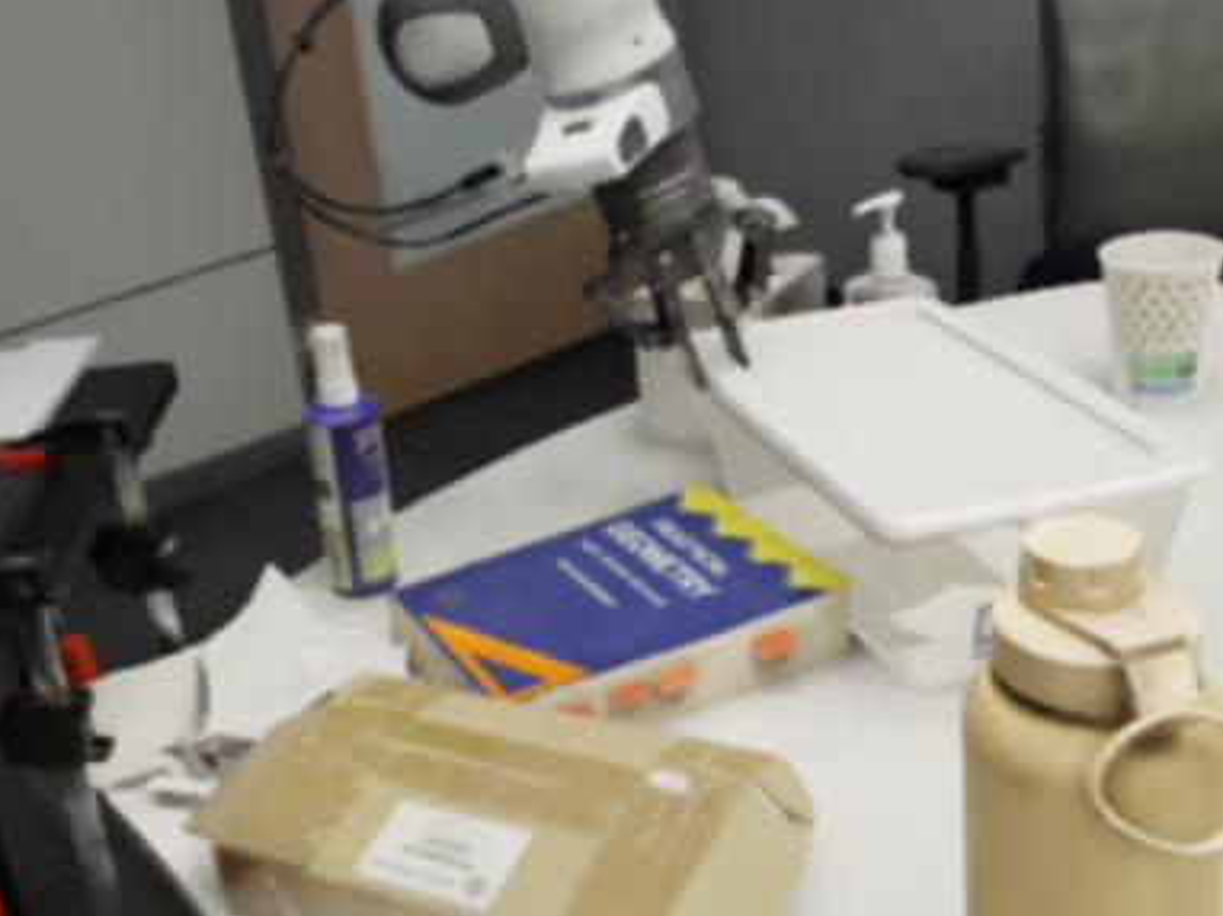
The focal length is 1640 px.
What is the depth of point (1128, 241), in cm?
126.2
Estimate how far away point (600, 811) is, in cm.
80.4
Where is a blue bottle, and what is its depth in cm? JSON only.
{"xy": [376, 565], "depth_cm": 115.2}
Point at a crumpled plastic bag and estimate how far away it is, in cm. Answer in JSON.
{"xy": [270, 690], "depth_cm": 104.7}
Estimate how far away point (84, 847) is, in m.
0.956
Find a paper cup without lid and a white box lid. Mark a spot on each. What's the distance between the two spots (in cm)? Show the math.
Paper cup without lid: at (1154, 277), depth ≈ 119.4 cm
White box lid: at (923, 395), depth ≈ 104.4 cm
Difference across the image ≈ 23.4 cm
Depth difference = 119.4 - 104.4 = 15.0 cm
Straight-line distance = √(difference across the image² + depth difference²) = √(23.4² + 15.0²) = 27.8 cm
